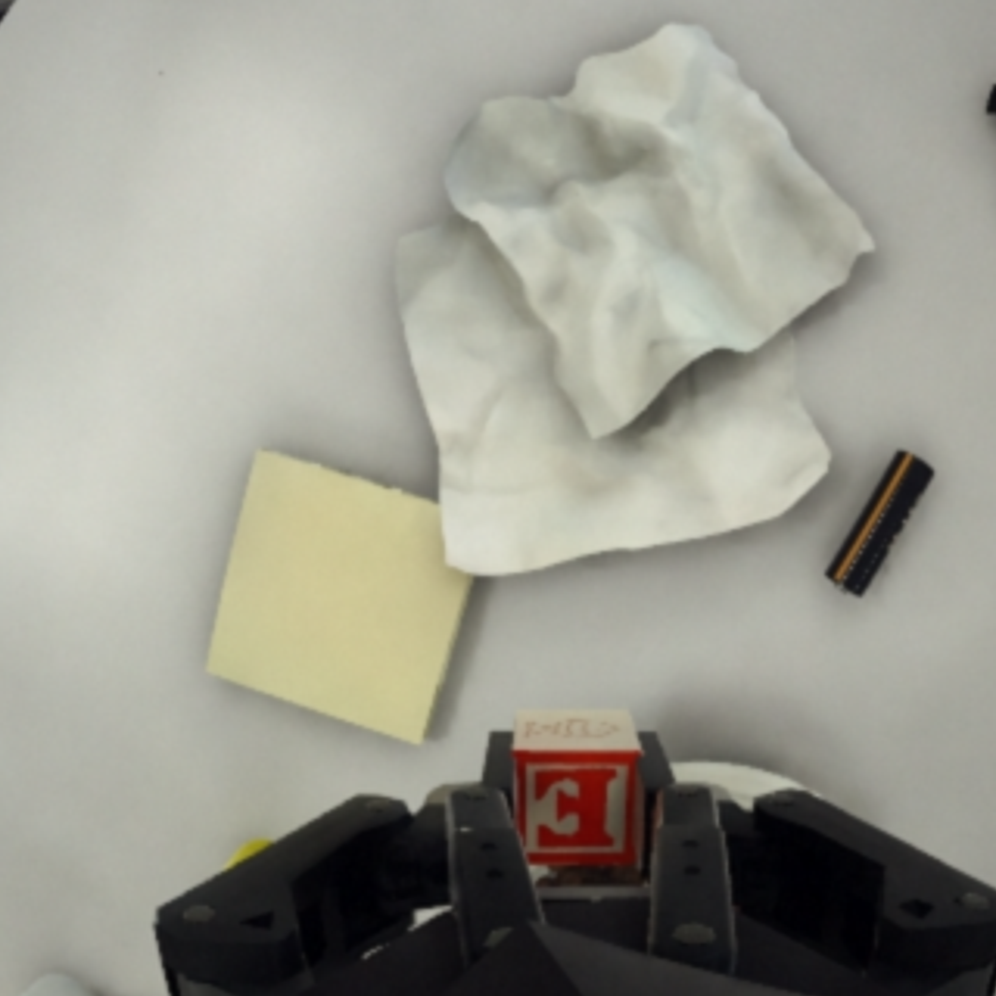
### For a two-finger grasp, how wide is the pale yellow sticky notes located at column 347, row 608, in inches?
3.0 inches

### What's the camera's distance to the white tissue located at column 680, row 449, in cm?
25.8 centimetres

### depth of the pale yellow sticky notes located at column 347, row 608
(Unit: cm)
26.9 centimetres

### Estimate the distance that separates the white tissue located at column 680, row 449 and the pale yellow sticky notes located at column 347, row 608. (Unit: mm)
114 millimetres

